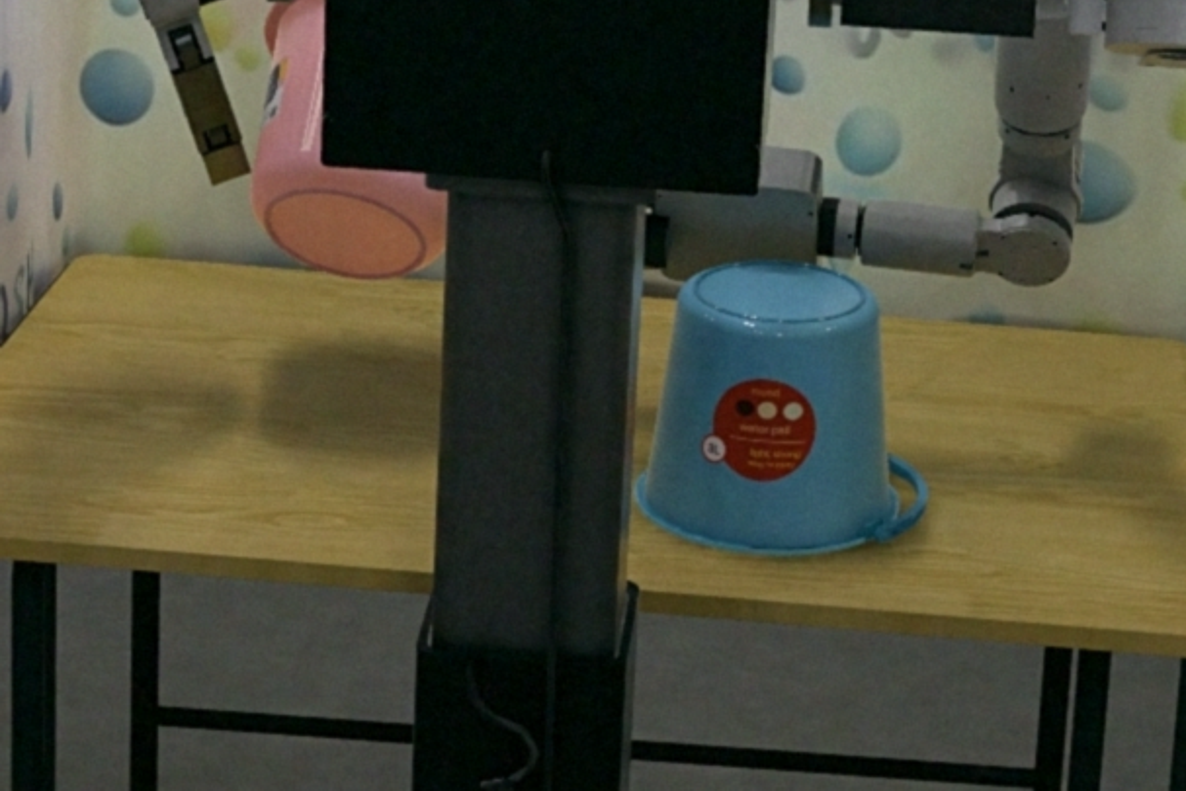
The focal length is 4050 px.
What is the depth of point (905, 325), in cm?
348.7
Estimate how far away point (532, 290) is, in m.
2.642
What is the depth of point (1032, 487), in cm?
315.9
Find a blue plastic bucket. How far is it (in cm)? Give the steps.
Location: (780, 469)
Edge pixels: (781, 262), (781, 554)
Span in the image = 554 - 262 = 292 px
Physical span ~ 23.2 cm
Depth = focal length * physical span / span in the image = 4050 * 23.2 / 292 = 321.8 cm
